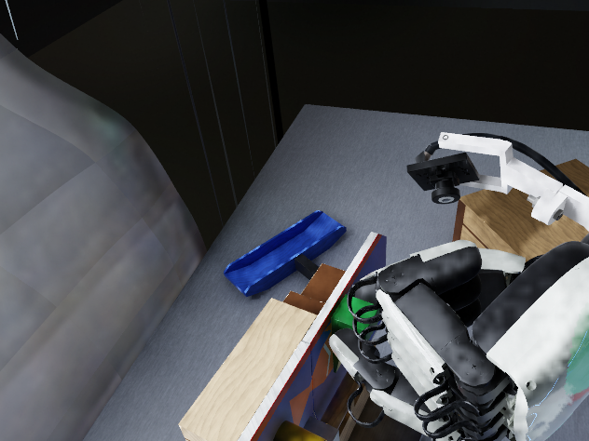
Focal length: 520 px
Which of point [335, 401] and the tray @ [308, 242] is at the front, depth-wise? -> Point [335, 401].
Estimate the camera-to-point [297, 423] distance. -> Approx. 323 millimeters.
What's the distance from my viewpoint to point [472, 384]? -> Approx. 211 millimeters.
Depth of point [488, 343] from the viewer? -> Approx. 213 millimeters.
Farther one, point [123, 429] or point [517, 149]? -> Point [123, 429].
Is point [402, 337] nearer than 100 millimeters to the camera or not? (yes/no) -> No.
